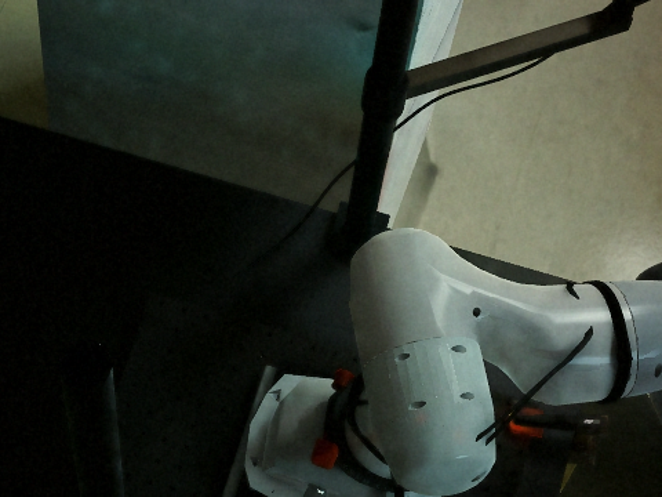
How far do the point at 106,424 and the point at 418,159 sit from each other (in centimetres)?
208.2

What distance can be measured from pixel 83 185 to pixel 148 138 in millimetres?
348

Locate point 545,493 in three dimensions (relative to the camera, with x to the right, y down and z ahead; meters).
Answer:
(0.237, 0.271, 2.212)

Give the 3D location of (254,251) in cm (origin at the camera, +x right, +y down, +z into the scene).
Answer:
(-8.8, 0.4, 230.5)

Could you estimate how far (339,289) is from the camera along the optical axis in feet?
7.525

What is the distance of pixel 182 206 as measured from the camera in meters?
2.322

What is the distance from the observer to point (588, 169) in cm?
337.4

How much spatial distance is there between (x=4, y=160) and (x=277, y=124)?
14.36 inches

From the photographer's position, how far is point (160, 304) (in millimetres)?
2264

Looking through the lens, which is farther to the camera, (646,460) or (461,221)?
(461,221)

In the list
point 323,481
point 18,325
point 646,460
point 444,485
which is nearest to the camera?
point 444,485

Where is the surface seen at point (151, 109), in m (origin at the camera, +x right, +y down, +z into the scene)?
(-0.233, -0.180, 2.585)

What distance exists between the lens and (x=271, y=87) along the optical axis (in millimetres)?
2428

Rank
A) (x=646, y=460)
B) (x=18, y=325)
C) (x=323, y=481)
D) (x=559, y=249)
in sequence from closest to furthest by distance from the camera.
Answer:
(x=323, y=481) < (x=18, y=325) < (x=646, y=460) < (x=559, y=249)

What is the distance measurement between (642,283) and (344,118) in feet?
2.084

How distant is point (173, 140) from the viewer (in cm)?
264.0

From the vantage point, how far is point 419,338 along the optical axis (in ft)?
5.906

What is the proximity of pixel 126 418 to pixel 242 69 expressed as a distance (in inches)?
18.59

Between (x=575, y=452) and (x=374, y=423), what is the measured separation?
20.27 inches

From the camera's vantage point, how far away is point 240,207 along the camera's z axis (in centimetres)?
232.6

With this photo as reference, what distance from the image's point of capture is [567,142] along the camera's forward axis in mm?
3391

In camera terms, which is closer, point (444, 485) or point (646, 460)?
point (444, 485)
